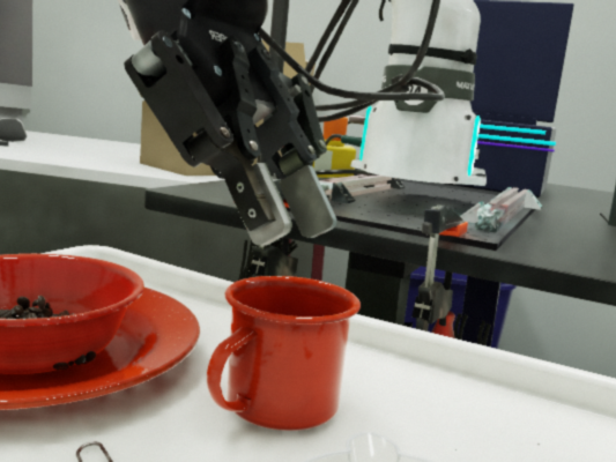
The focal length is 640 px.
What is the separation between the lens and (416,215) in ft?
2.686

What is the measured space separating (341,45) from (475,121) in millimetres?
1397

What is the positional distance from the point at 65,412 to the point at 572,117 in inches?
76.96

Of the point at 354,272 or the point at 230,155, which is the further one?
the point at 354,272

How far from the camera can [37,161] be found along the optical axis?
5.224 ft

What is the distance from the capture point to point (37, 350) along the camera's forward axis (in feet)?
1.398

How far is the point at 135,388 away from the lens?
44.9 centimetres

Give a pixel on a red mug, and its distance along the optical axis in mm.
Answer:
(297, 389), 402 mm

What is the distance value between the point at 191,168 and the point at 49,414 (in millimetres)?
1221

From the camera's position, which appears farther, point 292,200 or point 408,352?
point 408,352

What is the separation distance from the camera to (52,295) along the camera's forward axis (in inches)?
21.51

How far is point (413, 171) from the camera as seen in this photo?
2.613 feet

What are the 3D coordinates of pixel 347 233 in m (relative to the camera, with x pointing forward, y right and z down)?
(0.712, 0.044, 0.003)

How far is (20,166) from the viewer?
5.176 ft

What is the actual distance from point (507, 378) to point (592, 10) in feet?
5.893

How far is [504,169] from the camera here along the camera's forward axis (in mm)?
1234

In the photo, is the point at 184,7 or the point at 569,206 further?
the point at 569,206

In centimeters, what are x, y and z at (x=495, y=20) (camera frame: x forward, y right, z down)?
(123.0, 36.3, -40.9)
